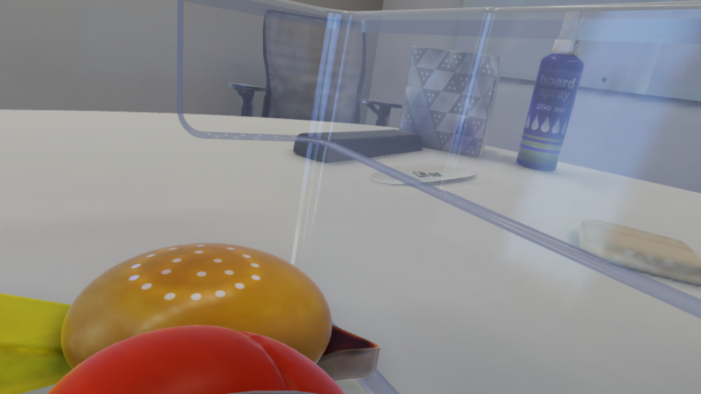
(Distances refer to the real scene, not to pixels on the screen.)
Q1. So how far is the point at (149,285) from the point at (118,347)?
A1. 4.9 centimetres

Q2. Compare the point at (156,252) with the point at (320,386): which one is closer to the camera?
A2. The point at (320,386)

Q3. whether the point at (261,266) is farther from the viewer than the point at (118,347)
A3. Yes

Q4. What's the camera's distance to the point at (3,343)?
A4. 10.9 centimetres

Q5. Taking 5 centimetres as the threshold, is the point at (149,285) beyond it from the camera?
A5. Yes

Q6. How far is the point at (172,368) from me, looking through this camera?
A6. 6.2 centimetres

